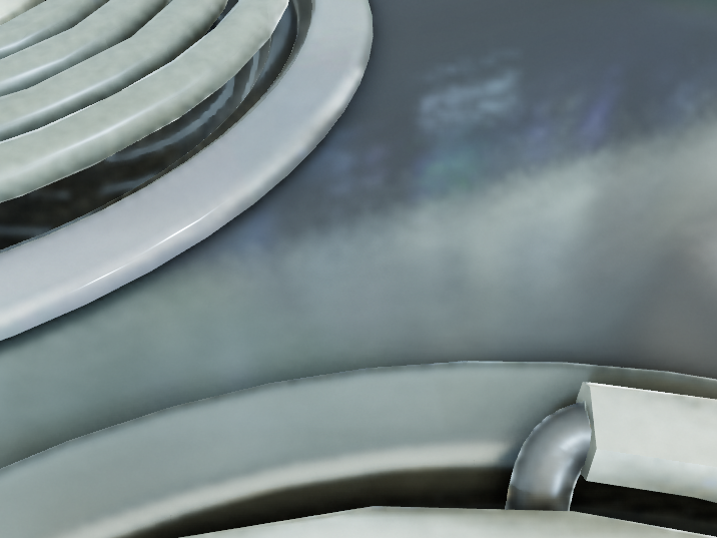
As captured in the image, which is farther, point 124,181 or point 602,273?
point 124,181

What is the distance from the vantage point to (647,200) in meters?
0.089

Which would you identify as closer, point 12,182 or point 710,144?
point 12,182

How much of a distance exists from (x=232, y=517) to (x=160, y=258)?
0.119 feet

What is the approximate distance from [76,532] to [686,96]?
4.25 inches

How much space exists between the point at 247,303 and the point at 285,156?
26 mm

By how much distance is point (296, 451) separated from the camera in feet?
0.193

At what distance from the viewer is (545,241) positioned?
3.30 inches

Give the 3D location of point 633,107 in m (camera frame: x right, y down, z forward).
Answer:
(0.044, -0.026, 0.105)

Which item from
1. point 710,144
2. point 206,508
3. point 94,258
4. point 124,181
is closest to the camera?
point 206,508

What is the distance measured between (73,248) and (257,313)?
0.025 metres

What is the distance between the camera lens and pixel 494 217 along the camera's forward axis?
0.087m

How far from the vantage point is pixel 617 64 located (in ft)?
0.377

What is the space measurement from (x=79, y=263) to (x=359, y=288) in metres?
0.035

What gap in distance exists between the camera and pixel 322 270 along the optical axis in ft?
0.263

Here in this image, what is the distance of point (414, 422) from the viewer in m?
0.061

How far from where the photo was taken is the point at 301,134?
0.095 meters

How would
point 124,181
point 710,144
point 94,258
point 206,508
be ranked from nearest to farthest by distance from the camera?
1. point 206,508
2. point 94,258
3. point 710,144
4. point 124,181

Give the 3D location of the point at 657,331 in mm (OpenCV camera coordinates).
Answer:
(34, 7, 74)

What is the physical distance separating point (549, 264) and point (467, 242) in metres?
0.010

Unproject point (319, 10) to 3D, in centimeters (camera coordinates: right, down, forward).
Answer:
(-0.8, -5.1, 12.3)

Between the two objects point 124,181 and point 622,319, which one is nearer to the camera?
point 622,319

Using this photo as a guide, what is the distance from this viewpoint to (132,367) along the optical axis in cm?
7.0
